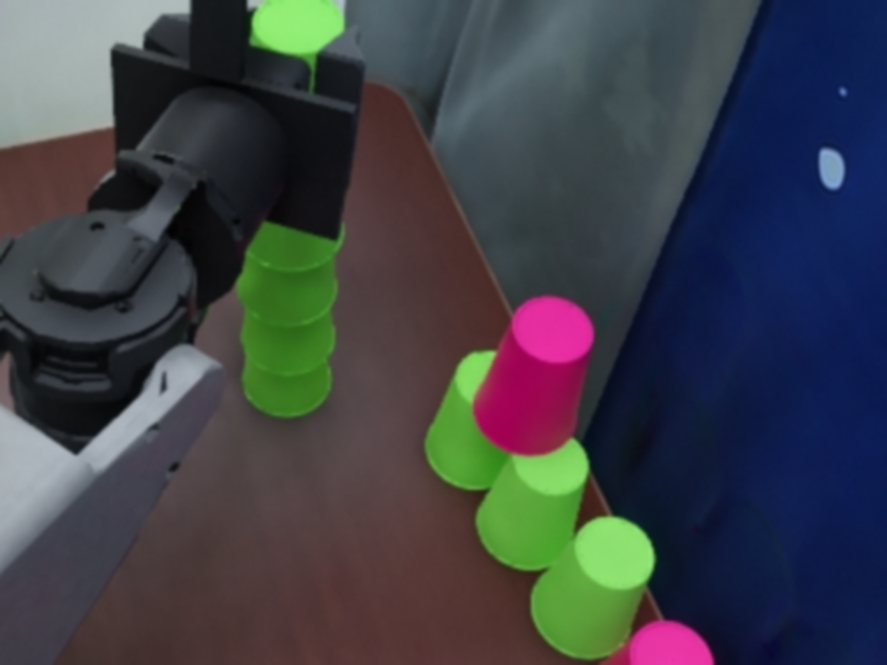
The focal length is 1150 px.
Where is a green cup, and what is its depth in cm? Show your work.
Pixel: (306, 386)
Edge pixels: (243, 387), (330, 387)
Span in the image = 330 − 243 = 87 px
Physical span ≈ 5.8 cm
Distance from the camera = focal length × physical span / span in the image = 1150 × 5.8 / 87 = 76.7 cm
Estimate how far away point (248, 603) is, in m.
0.683
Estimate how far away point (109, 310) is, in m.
0.358
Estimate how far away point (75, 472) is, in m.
0.331
